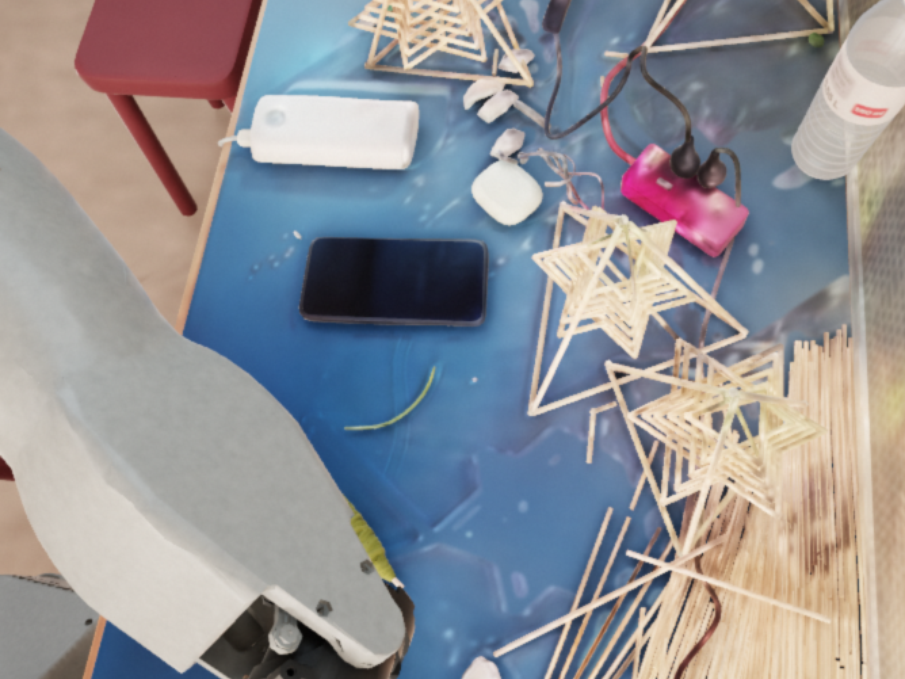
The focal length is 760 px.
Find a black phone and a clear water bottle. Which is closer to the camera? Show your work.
Black phone: at (335, 271), depth ≈ 68.7 cm
Clear water bottle: at (886, 52), depth ≈ 53.1 cm
Comparison: 53.1 < 68.7
Answer: clear water bottle
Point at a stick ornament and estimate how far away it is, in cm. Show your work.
Pixel: (772, 450)
Edges: (696, 348), (757, 506)
Size in the image = sqrt((757 - 696)^2 + (506 - 348)^2) = 169 px
Actual size ≈ 12.5 cm
Distance = focal length * actual size / size in the image = 760 * 12.5 / 169 = 56.2 cm
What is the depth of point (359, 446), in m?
0.644
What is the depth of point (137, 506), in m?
0.300
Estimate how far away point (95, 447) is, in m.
0.305
